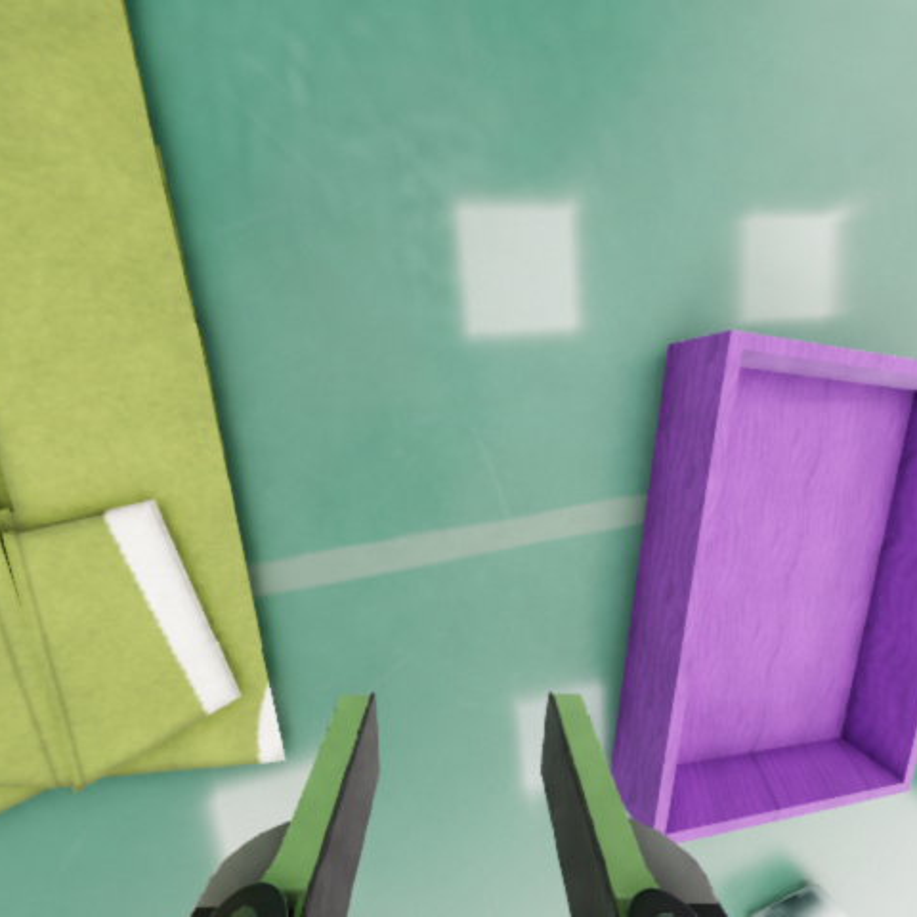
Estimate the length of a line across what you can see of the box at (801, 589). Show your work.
Actual span ≈ 27.7 cm
Edge pixels: (764, 823), (841, 347)
Span in the image = √((841 − 764)² + (823 − 347)²) = 482 px
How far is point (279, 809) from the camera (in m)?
0.191
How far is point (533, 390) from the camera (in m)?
0.192
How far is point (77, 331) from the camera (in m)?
0.139
